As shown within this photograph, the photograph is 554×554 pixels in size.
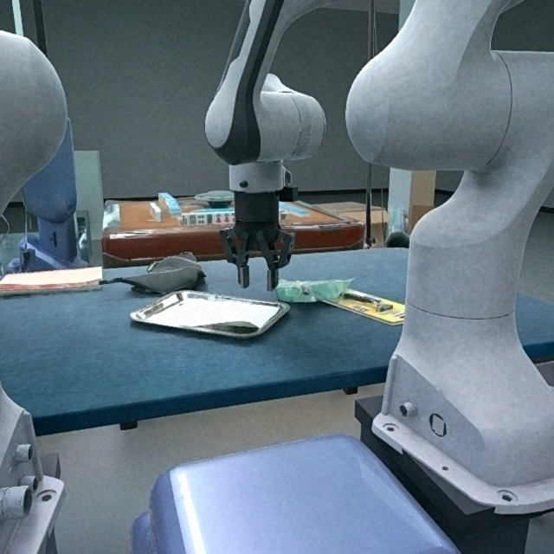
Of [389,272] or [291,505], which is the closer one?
[291,505]

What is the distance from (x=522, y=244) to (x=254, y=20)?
0.406 metres

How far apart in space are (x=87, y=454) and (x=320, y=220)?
122.9 cm

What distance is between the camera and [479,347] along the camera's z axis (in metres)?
0.496

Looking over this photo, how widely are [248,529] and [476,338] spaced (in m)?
0.273

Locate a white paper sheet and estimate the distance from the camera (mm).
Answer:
(190, 309), 977 mm

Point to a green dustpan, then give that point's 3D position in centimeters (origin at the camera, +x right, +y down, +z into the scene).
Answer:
[289,295], at (2.3, 3.4, 93.0)

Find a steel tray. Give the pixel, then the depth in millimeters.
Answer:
(140, 313), 931 millimeters

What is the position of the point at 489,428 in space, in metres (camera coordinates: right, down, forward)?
(0.188, 0.134, 0.454)

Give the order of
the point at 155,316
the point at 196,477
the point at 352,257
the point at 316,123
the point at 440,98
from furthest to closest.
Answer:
1. the point at 352,257
2. the point at 155,316
3. the point at 316,123
4. the point at 196,477
5. the point at 440,98

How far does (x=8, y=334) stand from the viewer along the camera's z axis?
86.5 cm

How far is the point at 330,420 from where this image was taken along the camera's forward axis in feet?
6.570

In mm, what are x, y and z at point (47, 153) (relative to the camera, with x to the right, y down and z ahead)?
(-168, -90, 374)

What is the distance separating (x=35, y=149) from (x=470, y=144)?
35.7 centimetres

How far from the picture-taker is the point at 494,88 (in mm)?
439

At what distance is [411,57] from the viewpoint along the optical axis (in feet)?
1.433

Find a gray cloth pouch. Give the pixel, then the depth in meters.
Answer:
(176,273), 1.096 meters

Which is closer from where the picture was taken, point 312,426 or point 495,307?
point 495,307

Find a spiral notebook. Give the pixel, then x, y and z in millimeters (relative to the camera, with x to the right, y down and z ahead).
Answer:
[22,288], at (-530, 24, 1067)

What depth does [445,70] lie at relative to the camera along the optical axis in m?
0.430

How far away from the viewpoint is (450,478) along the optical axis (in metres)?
0.469

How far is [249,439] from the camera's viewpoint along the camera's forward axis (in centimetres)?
187.7
